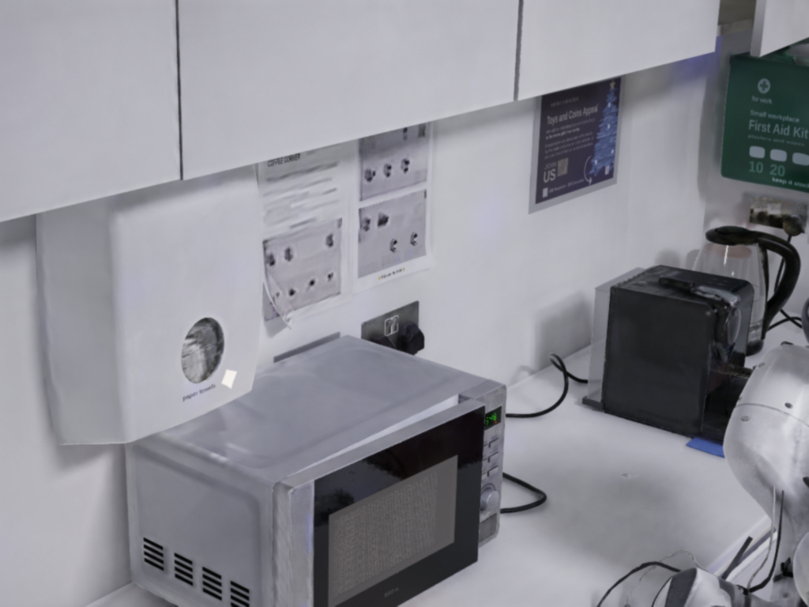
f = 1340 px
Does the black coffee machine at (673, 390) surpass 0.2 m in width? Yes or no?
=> Yes.
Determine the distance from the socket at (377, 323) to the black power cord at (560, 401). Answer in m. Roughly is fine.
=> About 0.4 m apart.
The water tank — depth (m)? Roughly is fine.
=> 2.3 m, roughly.
